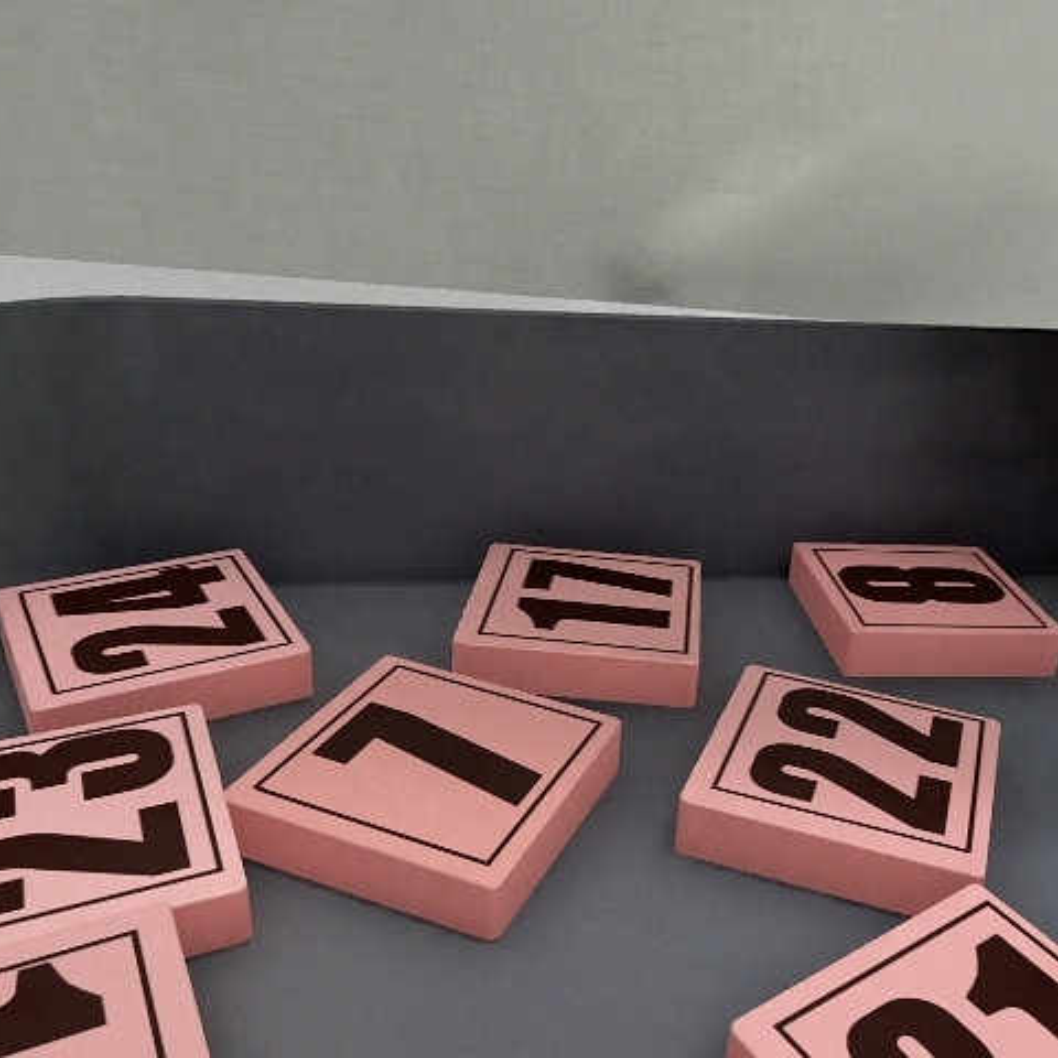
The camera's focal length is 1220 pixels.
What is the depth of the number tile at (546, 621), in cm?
15.4
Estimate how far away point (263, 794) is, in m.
0.12
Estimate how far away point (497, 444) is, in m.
0.17
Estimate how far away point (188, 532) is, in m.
0.17
